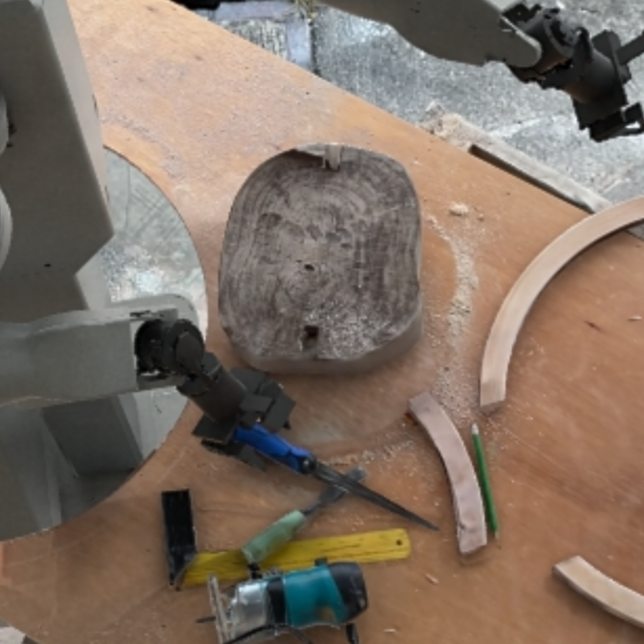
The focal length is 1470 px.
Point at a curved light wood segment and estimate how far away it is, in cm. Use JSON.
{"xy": [464, 475], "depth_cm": 183.1}
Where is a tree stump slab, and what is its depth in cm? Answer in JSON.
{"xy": [307, 273], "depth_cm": 188.5}
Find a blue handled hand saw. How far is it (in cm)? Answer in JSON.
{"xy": [317, 470], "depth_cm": 184.8}
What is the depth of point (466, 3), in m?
1.630
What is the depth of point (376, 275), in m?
1.876
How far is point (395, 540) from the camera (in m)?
1.827
